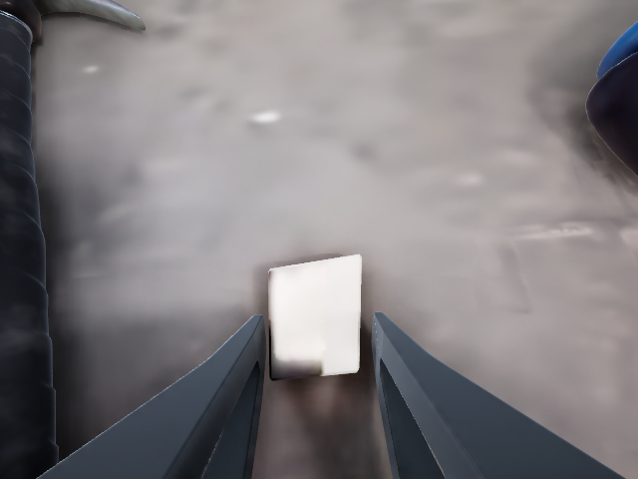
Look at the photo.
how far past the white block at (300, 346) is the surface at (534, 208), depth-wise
30 millimeters
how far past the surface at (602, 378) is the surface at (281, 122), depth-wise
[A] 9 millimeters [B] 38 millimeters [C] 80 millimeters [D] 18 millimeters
[B]
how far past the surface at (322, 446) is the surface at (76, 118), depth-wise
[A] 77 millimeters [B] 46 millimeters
[B]
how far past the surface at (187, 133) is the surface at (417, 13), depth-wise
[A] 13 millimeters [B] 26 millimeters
[B]
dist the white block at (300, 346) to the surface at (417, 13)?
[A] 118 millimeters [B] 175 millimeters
[B]
